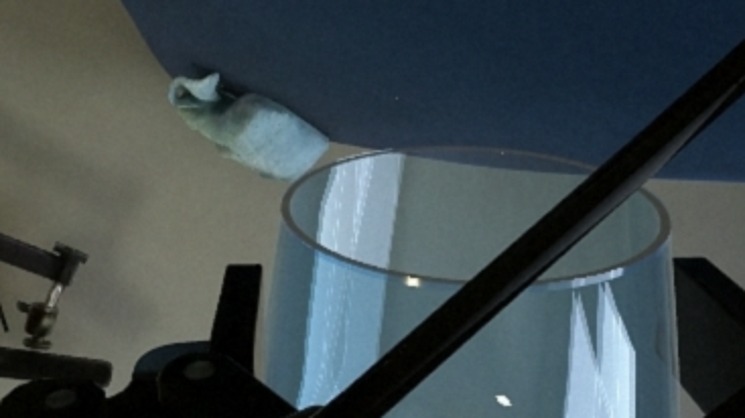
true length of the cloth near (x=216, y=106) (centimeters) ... 14.6
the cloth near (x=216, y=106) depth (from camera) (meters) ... 0.712
